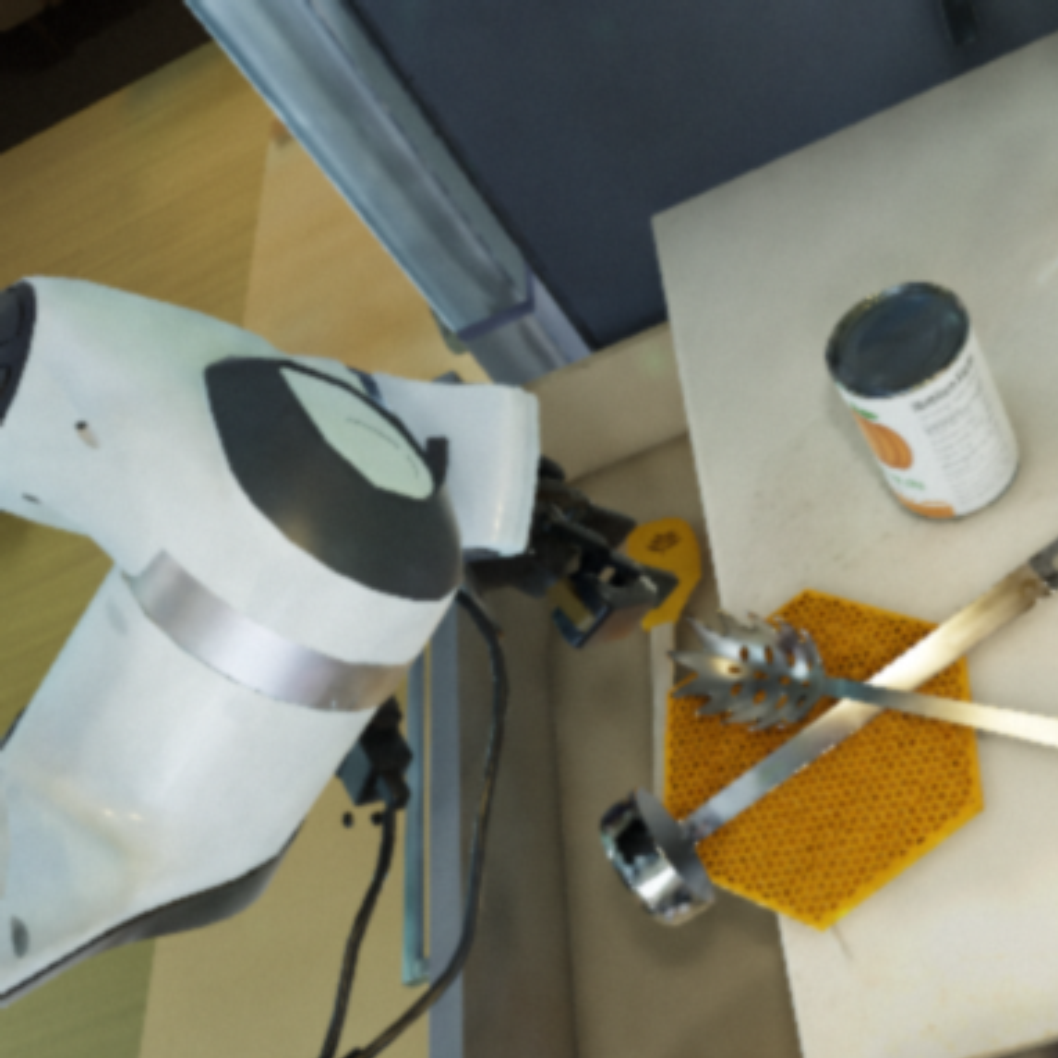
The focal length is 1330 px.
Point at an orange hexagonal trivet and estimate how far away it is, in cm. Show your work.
Location: (934, 782)
Edges: (745, 897), (974, 735)
Span in the image = √((974 − 745)² + (897 − 735)²) = 281 px
Physical span ≈ 13.8 cm
Distance from the camera = focal length × physical span / span in the image = 1330 × 13.8 / 281 = 65.3 cm
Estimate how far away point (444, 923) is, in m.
0.790
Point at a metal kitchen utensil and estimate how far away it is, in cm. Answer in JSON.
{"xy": [641, 829], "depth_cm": 62.6}
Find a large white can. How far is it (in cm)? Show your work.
Location: (920, 366)
Edges: (878, 291), (965, 517)
Span in the image = √((965 − 878)² + (517 − 291)²) = 242 px
Physical span ≈ 13.3 cm
Distance from the camera = focal length × physical span / span in the image = 1330 × 13.3 / 242 = 73.1 cm
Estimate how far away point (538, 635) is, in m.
1.058
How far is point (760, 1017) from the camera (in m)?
0.824
